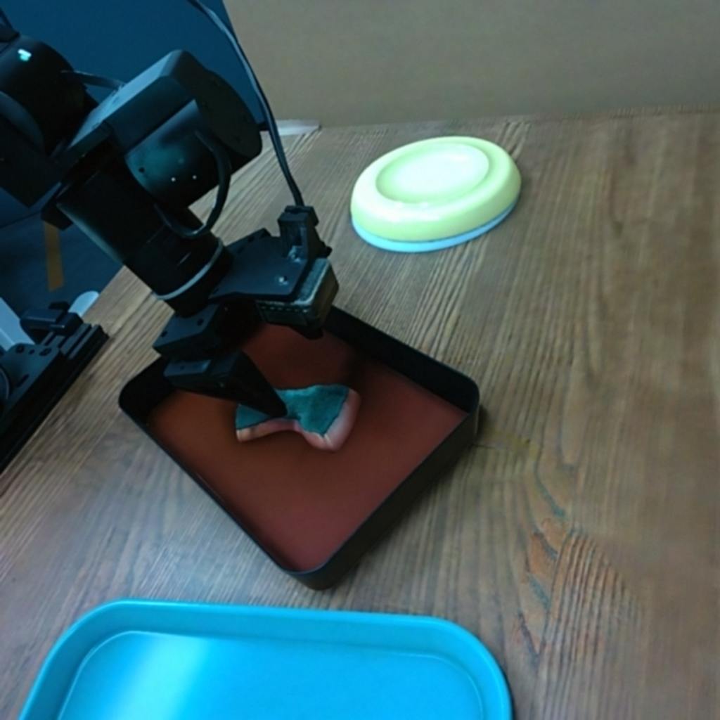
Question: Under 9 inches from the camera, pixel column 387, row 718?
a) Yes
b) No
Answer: b

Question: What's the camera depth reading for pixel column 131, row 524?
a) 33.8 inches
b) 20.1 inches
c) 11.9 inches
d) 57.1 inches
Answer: b

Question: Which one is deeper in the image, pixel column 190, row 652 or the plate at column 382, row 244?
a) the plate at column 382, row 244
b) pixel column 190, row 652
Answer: a

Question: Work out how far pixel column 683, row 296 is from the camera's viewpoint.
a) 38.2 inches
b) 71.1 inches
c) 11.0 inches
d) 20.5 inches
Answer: d

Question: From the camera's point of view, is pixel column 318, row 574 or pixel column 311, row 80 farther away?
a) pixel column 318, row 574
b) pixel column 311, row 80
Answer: b

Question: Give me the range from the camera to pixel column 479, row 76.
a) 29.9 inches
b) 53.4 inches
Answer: a

